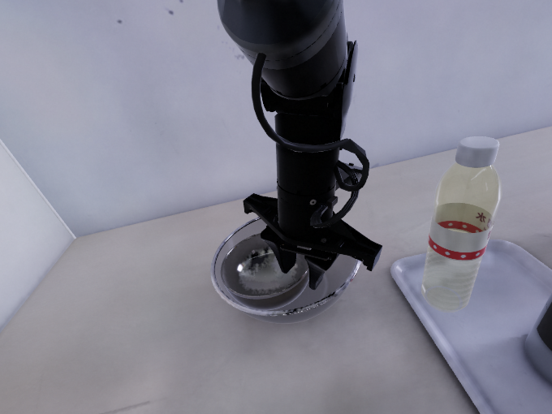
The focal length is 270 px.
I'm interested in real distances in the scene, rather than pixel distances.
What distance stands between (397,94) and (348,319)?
0.523 metres

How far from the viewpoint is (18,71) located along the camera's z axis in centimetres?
52.3

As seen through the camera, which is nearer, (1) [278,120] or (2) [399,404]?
(1) [278,120]

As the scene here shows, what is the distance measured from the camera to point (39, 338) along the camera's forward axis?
1.463 feet

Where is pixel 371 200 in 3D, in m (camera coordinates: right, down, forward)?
(0.209, -0.013, 0.597)

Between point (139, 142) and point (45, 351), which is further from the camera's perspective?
point (139, 142)

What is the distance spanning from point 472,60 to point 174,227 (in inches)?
30.81

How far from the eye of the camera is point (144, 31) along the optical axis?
51.7cm

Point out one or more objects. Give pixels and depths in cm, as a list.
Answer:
- water bottle [472, 178]: 25.1 cm

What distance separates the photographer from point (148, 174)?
65.4 cm

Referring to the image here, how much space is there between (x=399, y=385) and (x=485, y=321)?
13.9 centimetres

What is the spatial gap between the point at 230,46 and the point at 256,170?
26.8 centimetres

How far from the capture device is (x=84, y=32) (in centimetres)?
50.6

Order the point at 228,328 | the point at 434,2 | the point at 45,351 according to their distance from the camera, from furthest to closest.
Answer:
the point at 434,2
the point at 45,351
the point at 228,328

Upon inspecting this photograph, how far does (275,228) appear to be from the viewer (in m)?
0.287

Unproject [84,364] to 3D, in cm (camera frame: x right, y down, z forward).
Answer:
(-27.9, 22.9, 38.8)

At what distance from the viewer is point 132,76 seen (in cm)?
55.0

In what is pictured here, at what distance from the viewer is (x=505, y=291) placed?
357 millimetres
